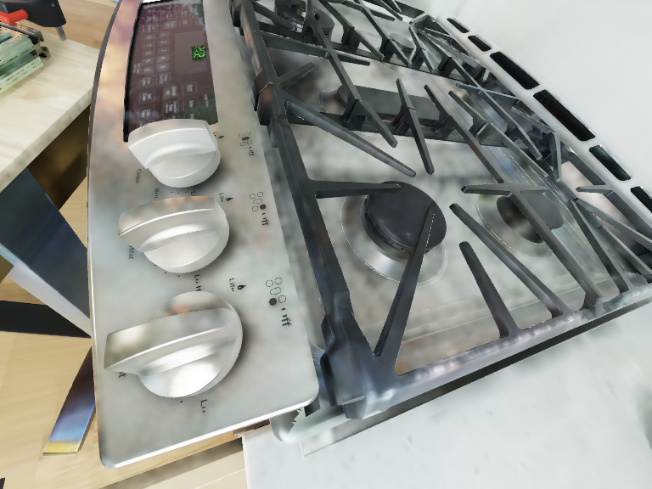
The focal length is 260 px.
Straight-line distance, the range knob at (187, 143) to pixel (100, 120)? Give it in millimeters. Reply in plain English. Just about 129 mm.
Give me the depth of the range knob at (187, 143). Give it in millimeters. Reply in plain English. Close to 182 mm.
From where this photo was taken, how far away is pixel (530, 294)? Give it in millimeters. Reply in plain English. I'd say 321 mm.
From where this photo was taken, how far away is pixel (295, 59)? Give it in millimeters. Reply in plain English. The depth is 455 mm.
